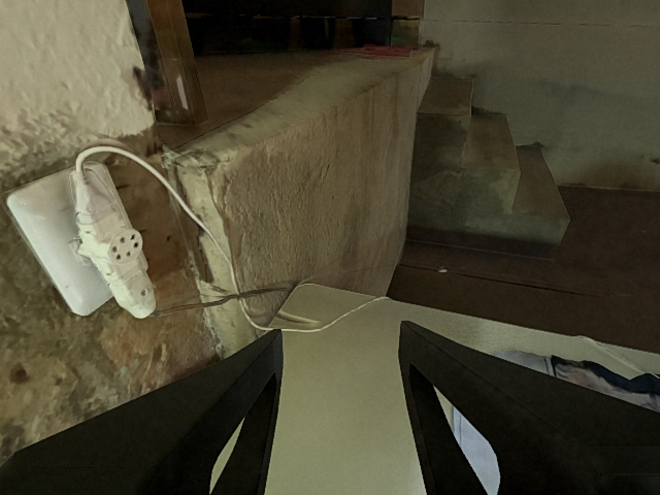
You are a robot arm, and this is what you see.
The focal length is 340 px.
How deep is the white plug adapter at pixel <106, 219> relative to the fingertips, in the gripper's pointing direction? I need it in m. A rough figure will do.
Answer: 0.17
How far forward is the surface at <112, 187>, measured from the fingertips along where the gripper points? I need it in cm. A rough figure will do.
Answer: 21
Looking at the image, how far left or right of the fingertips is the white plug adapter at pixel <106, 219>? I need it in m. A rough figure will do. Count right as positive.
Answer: -0.19
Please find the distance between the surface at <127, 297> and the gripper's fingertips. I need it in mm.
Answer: 271
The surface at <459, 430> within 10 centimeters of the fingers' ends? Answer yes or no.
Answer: no
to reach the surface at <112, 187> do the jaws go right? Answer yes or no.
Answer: no
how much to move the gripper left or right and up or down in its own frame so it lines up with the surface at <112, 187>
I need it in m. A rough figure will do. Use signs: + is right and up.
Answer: [-0.20, 0.02]
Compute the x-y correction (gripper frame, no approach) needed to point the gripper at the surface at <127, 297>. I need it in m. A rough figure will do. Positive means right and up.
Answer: [-0.19, -0.08]
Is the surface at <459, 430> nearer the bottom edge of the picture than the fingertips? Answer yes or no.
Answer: yes
